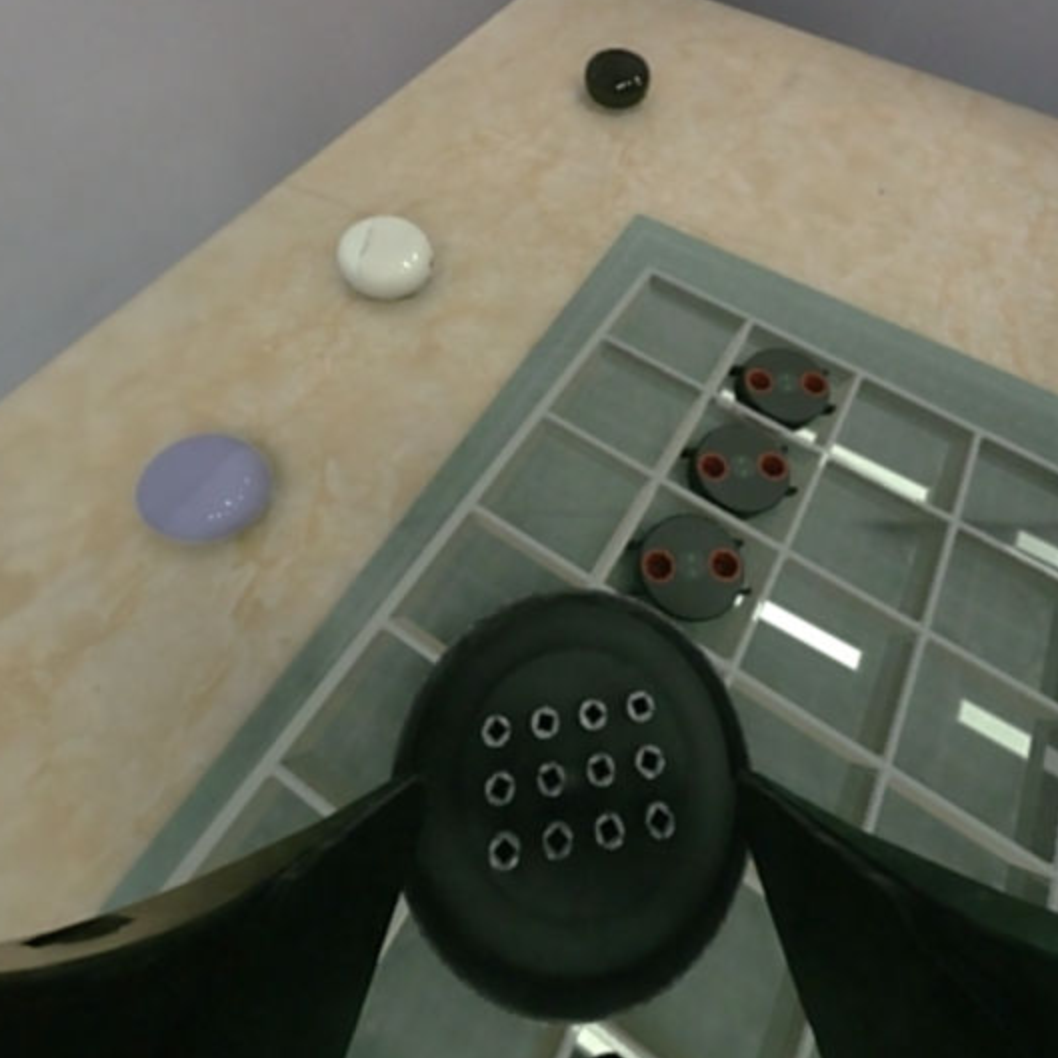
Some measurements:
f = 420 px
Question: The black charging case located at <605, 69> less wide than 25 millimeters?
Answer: no

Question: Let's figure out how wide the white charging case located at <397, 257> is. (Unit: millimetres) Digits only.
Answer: 48

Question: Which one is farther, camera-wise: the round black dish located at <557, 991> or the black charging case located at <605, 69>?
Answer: black charging case

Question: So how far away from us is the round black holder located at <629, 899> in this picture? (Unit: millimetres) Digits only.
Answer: 120

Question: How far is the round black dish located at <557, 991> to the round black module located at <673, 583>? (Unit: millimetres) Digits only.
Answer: 123

